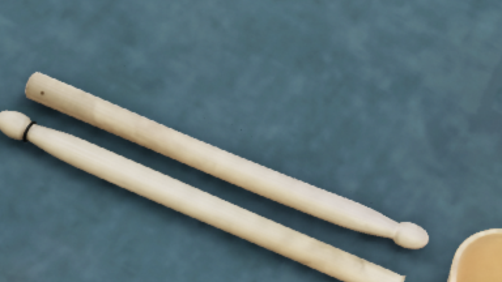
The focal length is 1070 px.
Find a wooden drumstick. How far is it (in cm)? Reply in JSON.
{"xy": [150, 135], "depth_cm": 58.6}
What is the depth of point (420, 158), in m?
0.647
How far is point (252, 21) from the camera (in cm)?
68.3
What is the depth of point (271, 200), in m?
0.597
